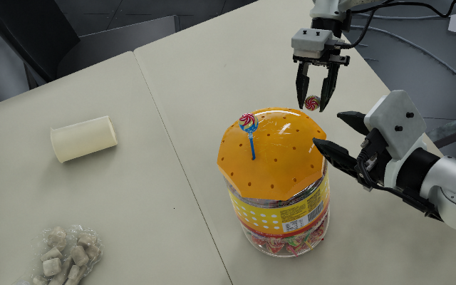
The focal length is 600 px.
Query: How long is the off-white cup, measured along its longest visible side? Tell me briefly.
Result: Looks like 11.7 cm.
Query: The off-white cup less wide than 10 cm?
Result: yes
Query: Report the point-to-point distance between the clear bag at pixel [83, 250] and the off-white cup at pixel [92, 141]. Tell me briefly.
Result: Just about 22.2 cm.
